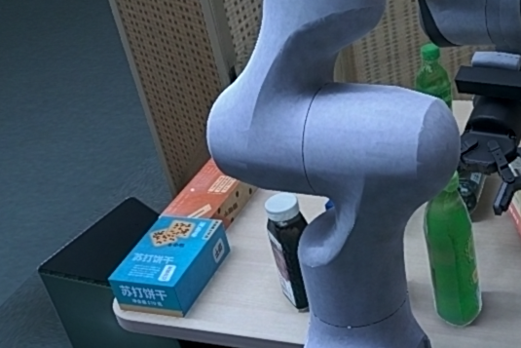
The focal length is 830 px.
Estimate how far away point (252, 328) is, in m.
1.124
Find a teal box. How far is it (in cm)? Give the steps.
Location: (183, 251)
Edge pixels: (134, 311), (212, 219)
Size in the image = √((212 − 134)² + (311 − 219)²) = 121 px
Real size ≈ 17.8 cm
Distance from the camera = focal length × real size ÷ size in the image = 830 × 17.8 ÷ 121 = 122.1 cm
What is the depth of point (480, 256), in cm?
118.7
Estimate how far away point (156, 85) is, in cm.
200.2
